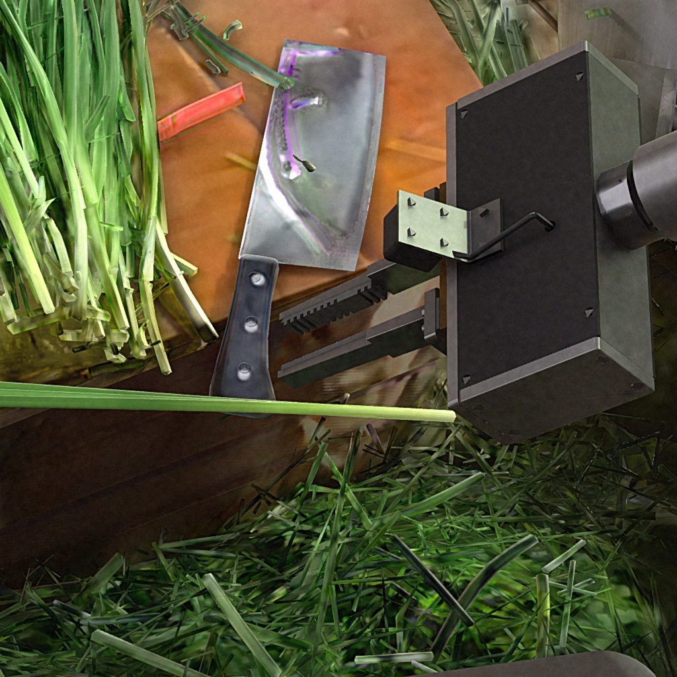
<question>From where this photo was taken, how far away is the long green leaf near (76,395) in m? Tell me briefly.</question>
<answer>Maybe 1.23 meters.</answer>
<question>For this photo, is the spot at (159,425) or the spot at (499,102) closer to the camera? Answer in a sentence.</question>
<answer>It looks like the spot at (499,102) is nearer.</answer>
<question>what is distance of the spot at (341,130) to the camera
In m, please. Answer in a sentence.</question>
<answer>I'd say 1.50 meters.</answer>
